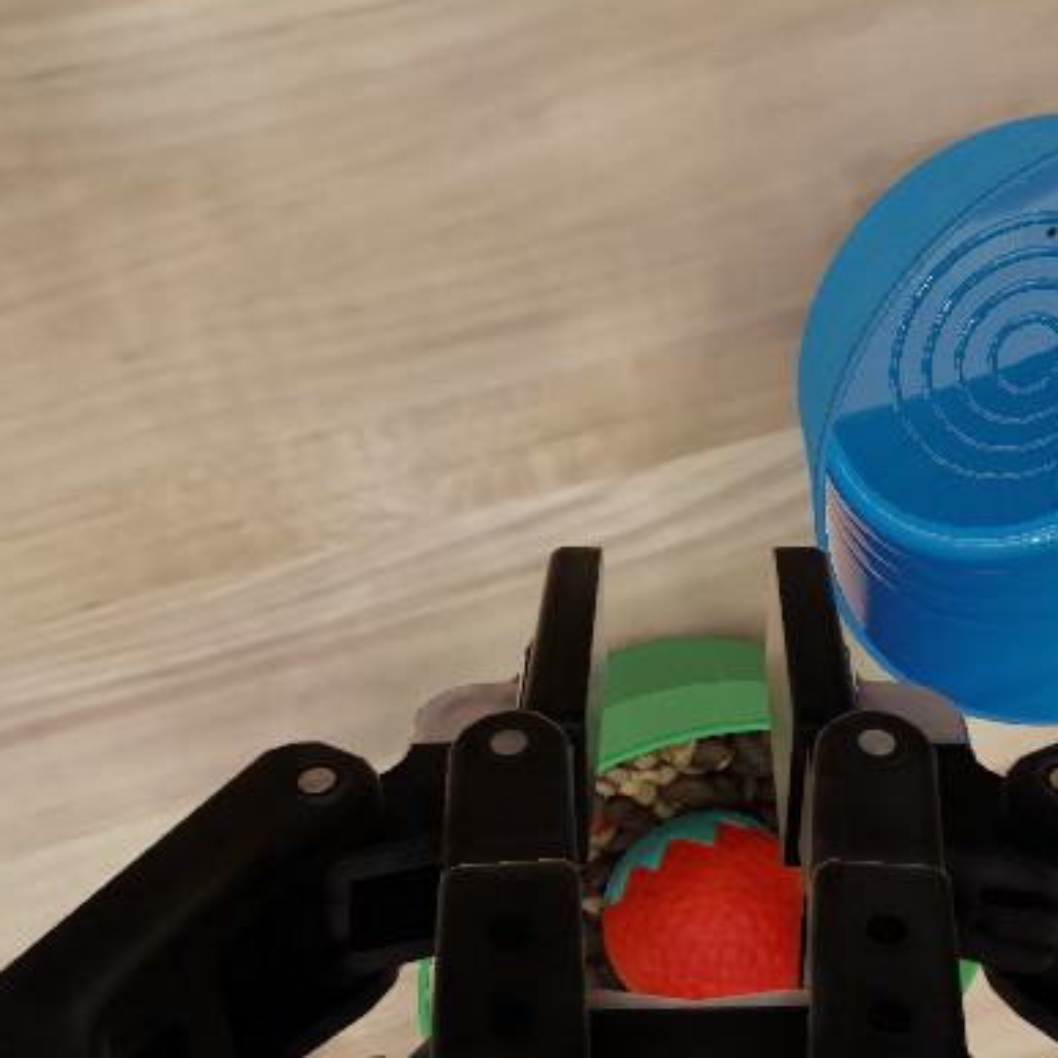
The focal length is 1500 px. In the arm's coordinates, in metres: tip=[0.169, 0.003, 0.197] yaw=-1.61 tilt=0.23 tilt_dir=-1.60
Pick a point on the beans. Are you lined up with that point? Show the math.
Beans: at (723, 788)
Going straight down, the gripper lands at: (560, 322)
Offset right in the image ≈ 0.028 m
Offset up in the image ≈ -0.100 m
Image right, in the arm's axes = (cos(yaw), sin(yaw)) = (cos(-1.61), sin(-1.61)) = (-0.039, -0.999)
Image up, in the arm's axes = (-sin(yaw), cos(yaw)) = (0.999, -0.039)
Move = offset right × image right + offset up × image up = 0.028 × (-0.039, -0.999) + (-0.100) × (0.999, -0.039) = (-0.101, -0.024) m
Target = tip + move = (0.169, 0.003) + (-0.101, -0.024) = (0.068, -0.021) m
Length of the move = √((-0.101)² + (-0.024)²) = 0.104 m
Lined up (within 0.02 m)? 0.104 ≥ 0.02, so no
